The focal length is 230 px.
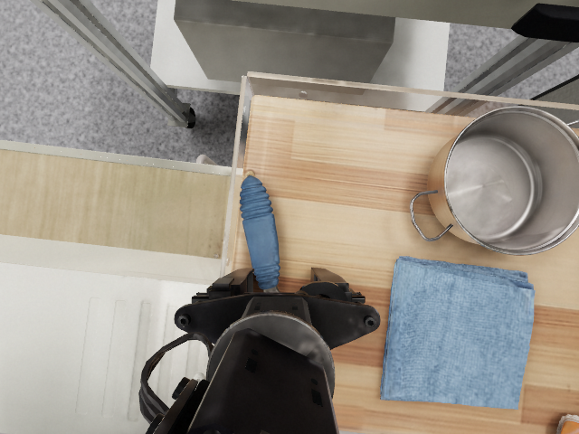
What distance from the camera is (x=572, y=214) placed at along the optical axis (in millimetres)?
157

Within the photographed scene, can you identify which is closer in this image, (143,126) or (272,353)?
(272,353)

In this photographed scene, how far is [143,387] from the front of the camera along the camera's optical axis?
7.4 centimetres

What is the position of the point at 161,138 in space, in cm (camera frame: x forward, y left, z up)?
(71.6, 39.1, 23.9)

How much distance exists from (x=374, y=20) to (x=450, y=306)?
1.389 ft

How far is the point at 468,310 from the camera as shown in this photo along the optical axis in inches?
6.92

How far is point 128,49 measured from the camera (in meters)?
0.40

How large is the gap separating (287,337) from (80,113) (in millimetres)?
974

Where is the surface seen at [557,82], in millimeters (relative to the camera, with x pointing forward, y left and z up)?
(723, -827, 414)

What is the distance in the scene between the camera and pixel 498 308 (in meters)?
0.18

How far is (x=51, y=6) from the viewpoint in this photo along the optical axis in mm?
302

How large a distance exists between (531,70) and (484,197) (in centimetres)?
28.5

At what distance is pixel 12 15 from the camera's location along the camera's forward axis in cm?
72.1

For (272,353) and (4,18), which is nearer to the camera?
(272,353)

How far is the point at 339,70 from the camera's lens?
446 millimetres

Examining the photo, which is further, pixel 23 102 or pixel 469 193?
pixel 23 102

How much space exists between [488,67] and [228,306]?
0.49m
